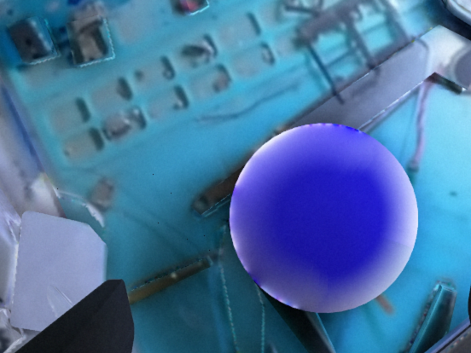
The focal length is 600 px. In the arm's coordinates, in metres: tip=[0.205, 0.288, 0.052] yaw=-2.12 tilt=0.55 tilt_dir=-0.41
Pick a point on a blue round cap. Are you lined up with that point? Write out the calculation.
Blue round cap: at (321, 252)
Where the gripper would land: (315, 255)
Gap right in the image ~ 0.002 m
Gap up in the image ~ 0.001 m
Image right, in the arm's axes = (cos(yaw), sin(yaw)) = (cos(-2.12), sin(-2.12)) = (-0.522, -0.853)
Image up, in the arm's axes = (-sin(yaw), cos(yaw)) = (0.853, -0.522)
Move = gap right * image right + gap up * image up = 0.002 * (-0.522, -0.853) + 0.001 * (0.853, -0.522) = (0.000, -0.002) m
New position = tip + move = (0.205, 0.288) + (0.000, -0.002) = (0.205, 0.286) m
Distance to move = sqrt(0.000**2 + (-0.002)**2) = 0.002 m
Lined up (within 0.02 m)? 0.002 < 0.02, so yes
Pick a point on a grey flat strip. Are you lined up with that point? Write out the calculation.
Grey flat strip: at (432, 54)
Where the gripper would land: (315, 255)
Gap right in the image ~ 0.033 m
Gap up in the image ~ 0.054 m
Image right, in the arm's axes = (cos(yaw), sin(yaw)) = (cos(-2.12), sin(-2.12)) = (-0.522, -0.853)
Image up, in the arm's axes = (-sin(yaw), cos(yaw)) = (0.853, -0.522)
Move = gap right * image right + gap up * image up = 0.033 * (-0.522, -0.853) + 0.054 * (0.853, -0.522) = (0.029, -0.056) m
New position = tip + move = (0.205, 0.288) + (0.029, -0.056) = (0.234, 0.232) m
Distance to move = sqrt(0.029**2 + (-0.056)**2) = 0.063 m
Lined up (within 0.02 m)? 0.063 >= 0.02, so no
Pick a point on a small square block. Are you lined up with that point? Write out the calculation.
Small square block: at (94, 48)
Where the gripper would land: (315, 255)
Gap right in the image ~ -0.065 m
Gap up in the image ~ 0.060 m
Image right, in the arm's axes = (cos(yaw), sin(yaw)) = (cos(-2.12), sin(-2.12)) = (-0.522, -0.853)
Image up, in the arm's axes = (-sin(yaw), cos(yaw)) = (0.853, -0.522)
Move = gap right * image right + gap up * image up = -0.065 * (-0.522, -0.853) + 0.060 * (0.853, -0.522) = (0.085, 0.024) m
New position = tip + move = (0.205, 0.288) + (0.085, 0.024) = (0.290, 0.312) m
Distance to move = sqrt(0.085**2 + 0.024**2) = 0.088 m
Lined up (within 0.02 m)? 0.088 >= 0.02, so no
